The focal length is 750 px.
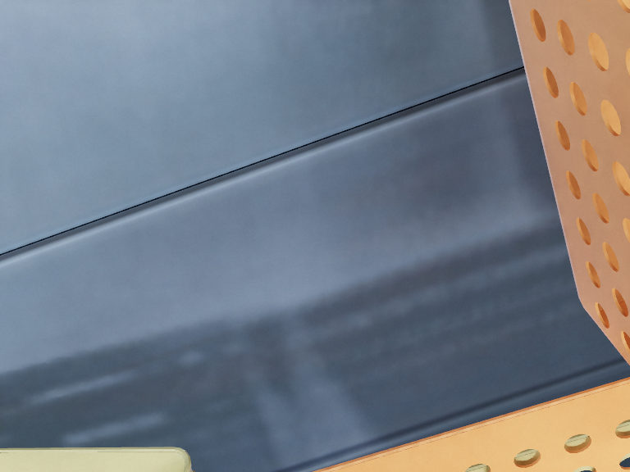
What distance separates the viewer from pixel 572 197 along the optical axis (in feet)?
0.66

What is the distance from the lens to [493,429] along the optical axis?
0.695 feet

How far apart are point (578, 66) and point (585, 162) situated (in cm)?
2.8

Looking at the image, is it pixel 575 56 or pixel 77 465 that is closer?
pixel 575 56

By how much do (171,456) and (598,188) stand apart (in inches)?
6.02

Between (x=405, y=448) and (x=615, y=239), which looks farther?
(x=405, y=448)

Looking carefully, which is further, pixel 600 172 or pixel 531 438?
pixel 531 438

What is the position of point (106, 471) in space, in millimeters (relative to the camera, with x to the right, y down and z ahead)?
(-71, 80, 253)

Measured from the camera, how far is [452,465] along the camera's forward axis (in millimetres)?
219

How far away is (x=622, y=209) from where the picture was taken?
0.557 ft

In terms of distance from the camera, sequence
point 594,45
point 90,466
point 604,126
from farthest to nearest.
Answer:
point 90,466, point 594,45, point 604,126

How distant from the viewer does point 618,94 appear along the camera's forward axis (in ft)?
0.49

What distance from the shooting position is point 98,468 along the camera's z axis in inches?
9.93

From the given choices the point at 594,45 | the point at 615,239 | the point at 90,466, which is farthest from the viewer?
the point at 90,466

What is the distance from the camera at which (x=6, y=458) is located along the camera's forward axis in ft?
0.86

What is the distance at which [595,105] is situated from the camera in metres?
0.16

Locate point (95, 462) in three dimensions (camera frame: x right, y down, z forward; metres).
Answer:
(-0.074, 0.076, 0.250)

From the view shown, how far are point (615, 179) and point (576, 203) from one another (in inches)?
1.32

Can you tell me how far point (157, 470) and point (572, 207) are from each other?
0.508 feet

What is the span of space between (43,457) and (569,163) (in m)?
0.20

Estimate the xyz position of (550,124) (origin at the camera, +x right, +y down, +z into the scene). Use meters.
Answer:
(0.062, -0.029, 0.196)

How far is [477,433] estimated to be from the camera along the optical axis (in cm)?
21.2

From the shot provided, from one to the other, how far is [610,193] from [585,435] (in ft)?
0.28
